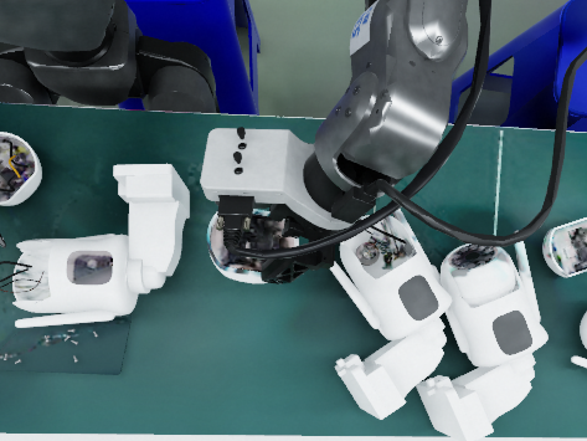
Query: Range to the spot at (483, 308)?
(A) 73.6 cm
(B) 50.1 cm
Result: (B) 50.1 cm
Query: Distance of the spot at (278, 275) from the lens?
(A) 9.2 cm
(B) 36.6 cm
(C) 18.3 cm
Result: (B) 36.6 cm
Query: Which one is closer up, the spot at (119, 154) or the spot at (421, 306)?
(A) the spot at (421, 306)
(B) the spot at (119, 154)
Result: (A) the spot at (421, 306)
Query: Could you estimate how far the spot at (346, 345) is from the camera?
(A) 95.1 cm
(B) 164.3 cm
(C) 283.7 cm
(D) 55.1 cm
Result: (D) 55.1 cm
